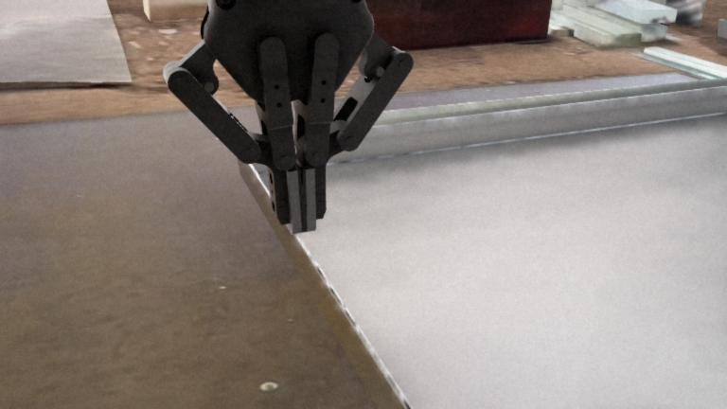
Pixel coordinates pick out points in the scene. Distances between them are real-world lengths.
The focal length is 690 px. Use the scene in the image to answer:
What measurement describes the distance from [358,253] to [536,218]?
134mm

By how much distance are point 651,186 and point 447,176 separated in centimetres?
15.7

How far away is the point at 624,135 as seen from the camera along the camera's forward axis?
2.160 ft

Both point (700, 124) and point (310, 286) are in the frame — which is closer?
point (310, 286)

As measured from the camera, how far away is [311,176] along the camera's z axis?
363mm

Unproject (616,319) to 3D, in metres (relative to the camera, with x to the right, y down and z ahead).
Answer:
(0.132, 0.060, 0.363)

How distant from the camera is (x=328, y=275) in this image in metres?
0.41

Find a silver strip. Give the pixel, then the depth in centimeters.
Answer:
[708, 73], 110.9 centimeters

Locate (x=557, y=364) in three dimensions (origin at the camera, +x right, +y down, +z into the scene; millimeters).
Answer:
(91, 75, 327)

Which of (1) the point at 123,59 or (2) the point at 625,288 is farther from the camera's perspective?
(1) the point at 123,59

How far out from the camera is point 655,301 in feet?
1.24

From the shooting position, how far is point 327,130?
35.5cm

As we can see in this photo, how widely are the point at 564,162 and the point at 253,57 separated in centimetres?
34.5

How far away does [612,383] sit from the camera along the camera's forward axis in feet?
1.03

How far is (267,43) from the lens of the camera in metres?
0.32

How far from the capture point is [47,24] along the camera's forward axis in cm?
133.8

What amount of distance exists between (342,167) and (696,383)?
33.9cm

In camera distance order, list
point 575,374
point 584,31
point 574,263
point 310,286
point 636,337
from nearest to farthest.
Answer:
point 575,374 → point 636,337 → point 310,286 → point 574,263 → point 584,31
